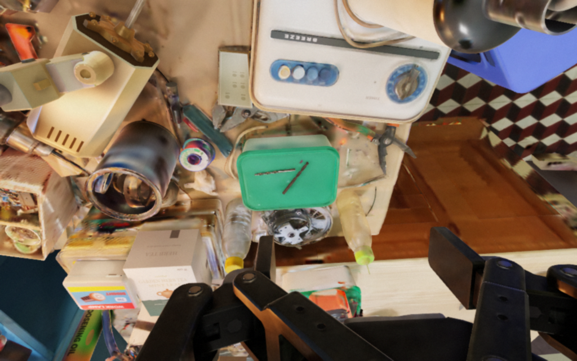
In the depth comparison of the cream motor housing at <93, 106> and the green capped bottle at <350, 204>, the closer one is the cream motor housing.
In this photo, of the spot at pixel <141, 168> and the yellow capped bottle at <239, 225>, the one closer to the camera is the spot at pixel <141, 168>.
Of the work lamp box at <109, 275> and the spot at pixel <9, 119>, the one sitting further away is the work lamp box at <109, 275>.
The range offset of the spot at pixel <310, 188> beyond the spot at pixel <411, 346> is 460mm.
